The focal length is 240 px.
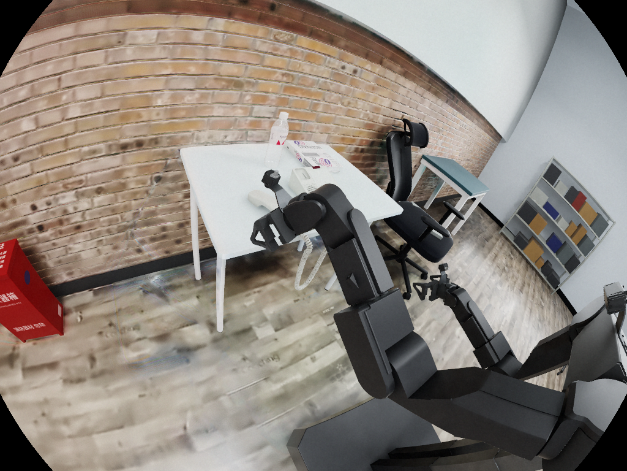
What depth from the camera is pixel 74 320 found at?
0.787 m

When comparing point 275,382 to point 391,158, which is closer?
point 275,382

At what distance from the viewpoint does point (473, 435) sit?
191mm

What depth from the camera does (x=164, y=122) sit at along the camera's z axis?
743 mm

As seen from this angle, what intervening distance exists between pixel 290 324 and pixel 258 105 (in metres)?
1.132

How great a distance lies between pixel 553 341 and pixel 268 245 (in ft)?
2.484

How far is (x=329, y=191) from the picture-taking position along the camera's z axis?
1.331 ft

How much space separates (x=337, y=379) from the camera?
3.671ft

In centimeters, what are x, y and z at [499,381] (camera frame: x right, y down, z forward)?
(24.2, 18.9, 20.7)

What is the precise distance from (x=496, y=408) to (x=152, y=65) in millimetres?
1175

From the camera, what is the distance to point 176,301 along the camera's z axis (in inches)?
45.05

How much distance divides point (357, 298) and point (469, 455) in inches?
21.95

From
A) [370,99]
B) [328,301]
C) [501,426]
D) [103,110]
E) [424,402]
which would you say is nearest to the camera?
[501,426]

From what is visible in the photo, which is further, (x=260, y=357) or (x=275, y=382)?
(x=260, y=357)

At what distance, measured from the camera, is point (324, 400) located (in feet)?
3.342

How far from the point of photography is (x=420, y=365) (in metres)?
0.329

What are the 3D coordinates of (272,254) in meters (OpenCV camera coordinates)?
(-0.276, 0.131, 1.618)
